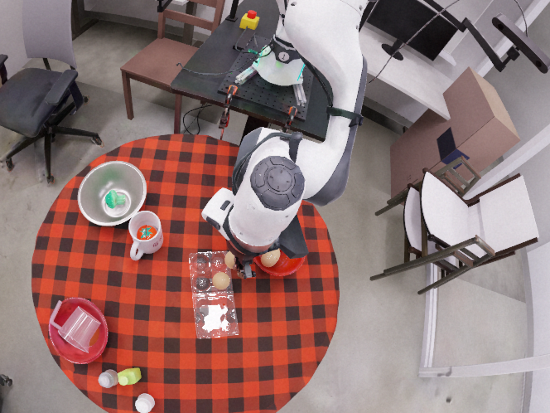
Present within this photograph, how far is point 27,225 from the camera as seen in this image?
1.20 m

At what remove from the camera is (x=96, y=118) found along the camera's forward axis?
1653 mm

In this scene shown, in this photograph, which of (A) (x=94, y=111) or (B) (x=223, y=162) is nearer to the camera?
(B) (x=223, y=162)

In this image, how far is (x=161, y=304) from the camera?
653 mm

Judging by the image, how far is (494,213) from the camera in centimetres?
129.9

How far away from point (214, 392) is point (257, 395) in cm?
10.9

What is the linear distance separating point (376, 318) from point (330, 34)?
1677 millimetres

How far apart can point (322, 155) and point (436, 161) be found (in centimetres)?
161.3

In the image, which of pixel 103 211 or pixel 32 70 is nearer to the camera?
pixel 103 211

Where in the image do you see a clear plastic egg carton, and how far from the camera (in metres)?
(209, 306), 0.688 metres

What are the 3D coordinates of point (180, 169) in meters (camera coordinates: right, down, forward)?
(-0.296, -0.115, 0.843)

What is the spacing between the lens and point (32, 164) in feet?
4.46

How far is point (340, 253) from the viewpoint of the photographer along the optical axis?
173.8cm

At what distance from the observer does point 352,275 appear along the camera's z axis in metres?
1.69

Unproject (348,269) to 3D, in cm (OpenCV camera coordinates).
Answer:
(46.0, 39.6, 169.9)

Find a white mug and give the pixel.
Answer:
[139,216]

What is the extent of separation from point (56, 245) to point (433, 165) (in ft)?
6.63

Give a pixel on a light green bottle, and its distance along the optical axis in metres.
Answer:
(131,377), 0.479 metres

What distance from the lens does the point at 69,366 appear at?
496mm

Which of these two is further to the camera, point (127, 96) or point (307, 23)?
point (127, 96)
